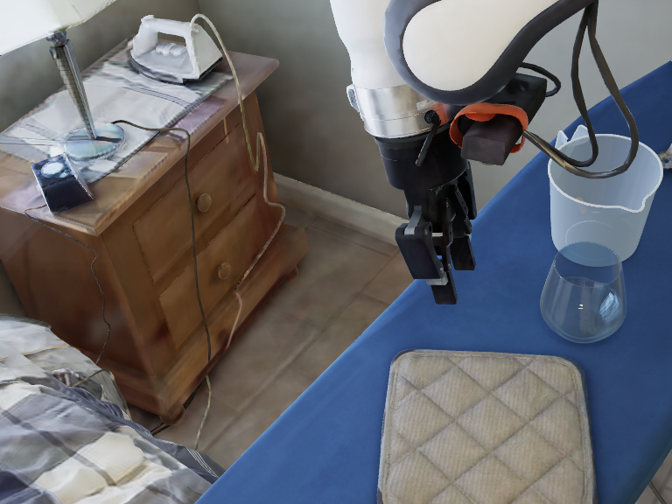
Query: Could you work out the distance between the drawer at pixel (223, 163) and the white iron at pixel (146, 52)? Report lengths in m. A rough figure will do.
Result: 0.3 m
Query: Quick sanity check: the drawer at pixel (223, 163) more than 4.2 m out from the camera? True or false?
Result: false
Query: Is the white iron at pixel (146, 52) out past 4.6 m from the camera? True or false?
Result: false
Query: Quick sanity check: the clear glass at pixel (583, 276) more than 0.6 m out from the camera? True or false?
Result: true
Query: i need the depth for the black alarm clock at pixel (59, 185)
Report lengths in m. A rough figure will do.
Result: 1.7 m
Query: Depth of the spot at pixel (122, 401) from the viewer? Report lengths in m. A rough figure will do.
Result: 1.6 m
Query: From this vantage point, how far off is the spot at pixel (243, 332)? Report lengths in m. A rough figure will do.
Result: 2.4 m
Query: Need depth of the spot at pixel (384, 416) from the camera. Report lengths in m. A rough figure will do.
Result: 1.0 m
